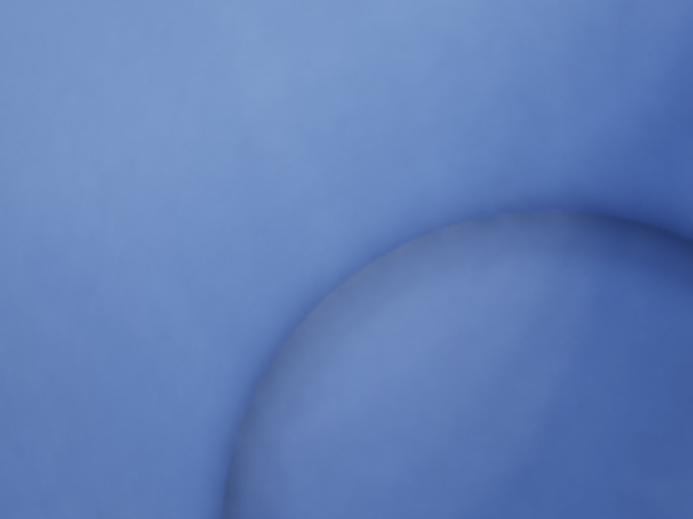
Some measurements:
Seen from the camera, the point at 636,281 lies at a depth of 6.1 inches.
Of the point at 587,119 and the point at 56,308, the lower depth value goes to the point at 56,308.
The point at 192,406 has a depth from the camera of 5.6 inches.
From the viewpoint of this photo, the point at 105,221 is 4.8 inches away.
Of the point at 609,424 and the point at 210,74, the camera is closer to the point at 210,74.
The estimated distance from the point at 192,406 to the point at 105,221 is 0.9 inches.
